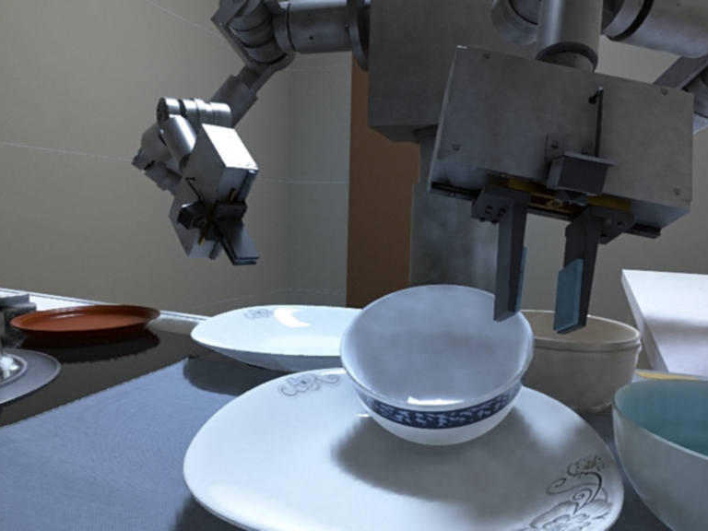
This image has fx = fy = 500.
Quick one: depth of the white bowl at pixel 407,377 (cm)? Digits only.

35.2

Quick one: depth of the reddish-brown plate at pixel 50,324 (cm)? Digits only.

59.4

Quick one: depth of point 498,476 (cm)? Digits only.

26.5

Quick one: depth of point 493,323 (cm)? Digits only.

33.8

